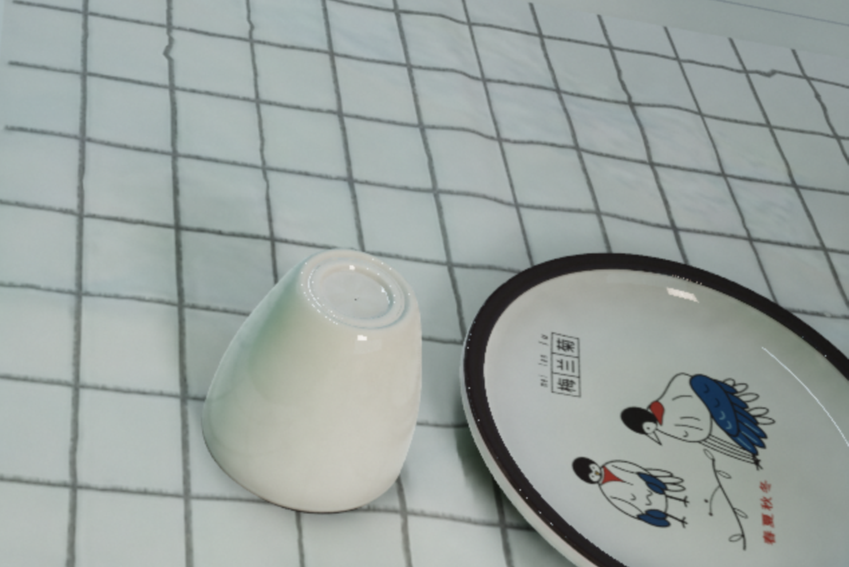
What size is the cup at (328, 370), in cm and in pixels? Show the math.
Actual size ≈ 9.3 cm
Opposite edges: (274, 505), (374, 256)
Apparent size = √((374 − 274)² + (505 − 256)²) = 268 px
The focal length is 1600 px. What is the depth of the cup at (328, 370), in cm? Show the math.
Depth = focal length × actual size ÷ apparent size = 1600 × 9.3 ÷ 268 = 55.5 cm
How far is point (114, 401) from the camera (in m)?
0.575
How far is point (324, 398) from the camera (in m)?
0.531
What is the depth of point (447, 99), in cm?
76.1
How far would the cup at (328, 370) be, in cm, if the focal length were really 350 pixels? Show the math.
Depth = focal length × actual size ÷ apparent size = 350 × 9.3 ÷ 268 = 12.1 cm
